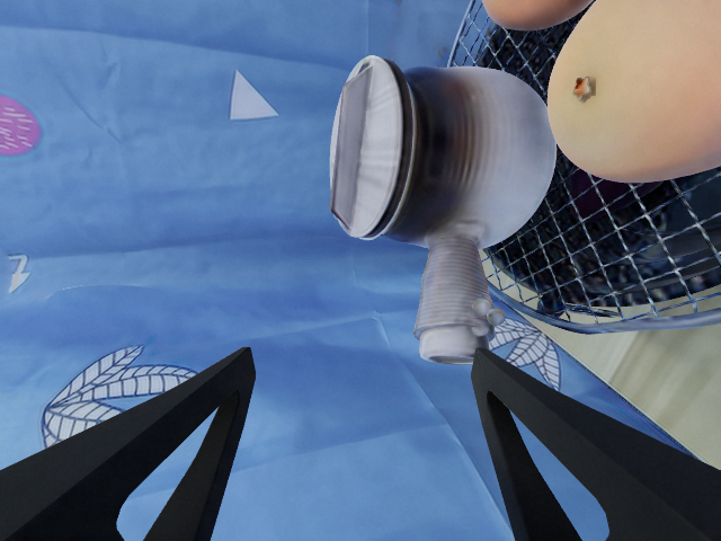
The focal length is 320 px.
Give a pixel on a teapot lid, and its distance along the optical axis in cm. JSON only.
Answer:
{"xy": [363, 195], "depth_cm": 17.9}

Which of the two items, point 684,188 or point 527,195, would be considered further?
point 684,188

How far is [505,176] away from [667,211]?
0.501ft

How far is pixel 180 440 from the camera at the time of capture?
0.072 m

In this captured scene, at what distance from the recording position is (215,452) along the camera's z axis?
9.2cm

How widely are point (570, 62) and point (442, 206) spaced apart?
0.251ft

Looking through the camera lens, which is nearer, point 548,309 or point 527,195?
point 527,195

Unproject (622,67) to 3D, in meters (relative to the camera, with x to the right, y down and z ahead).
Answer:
(0.081, -0.063, 0.098)

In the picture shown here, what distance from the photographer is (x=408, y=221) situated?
0.595 feet

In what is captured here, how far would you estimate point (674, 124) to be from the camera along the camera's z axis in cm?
9.4

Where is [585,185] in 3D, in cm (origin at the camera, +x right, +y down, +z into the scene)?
(16.5, -6.2, 23.1)

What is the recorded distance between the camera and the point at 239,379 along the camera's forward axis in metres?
0.102

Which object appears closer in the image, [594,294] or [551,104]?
[551,104]

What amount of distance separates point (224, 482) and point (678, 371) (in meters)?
0.370

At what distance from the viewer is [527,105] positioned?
0.556 ft

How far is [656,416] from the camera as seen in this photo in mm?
296

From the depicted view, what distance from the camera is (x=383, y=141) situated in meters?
0.154

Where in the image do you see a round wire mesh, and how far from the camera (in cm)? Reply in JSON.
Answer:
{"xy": [601, 328], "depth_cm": 16.6}

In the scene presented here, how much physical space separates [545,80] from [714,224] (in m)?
0.162
